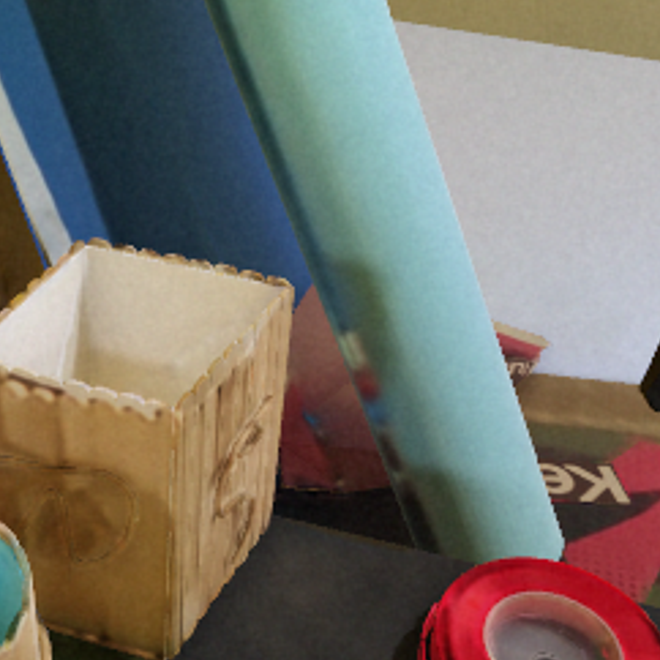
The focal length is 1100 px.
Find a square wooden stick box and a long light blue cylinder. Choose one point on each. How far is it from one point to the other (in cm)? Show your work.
Square wooden stick box: pixel (121, 467), depth ~ 38.8 cm
Long light blue cylinder: pixel (323, 72), depth ~ 62.8 cm
Gap in the image plane ~ 20.0 cm
Depth gap = 62.8 - 38.8 = 24.0 cm
Distance = sqrt(gap in the image plane**2 + depth gap**2) = sqrt(20.0**2 + 24.0**2) = 31.2 cm
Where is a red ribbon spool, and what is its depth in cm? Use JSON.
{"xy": [549, 628], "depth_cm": 46.4}
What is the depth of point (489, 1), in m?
1.699
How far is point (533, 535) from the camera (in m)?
0.718
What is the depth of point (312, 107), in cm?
63.4
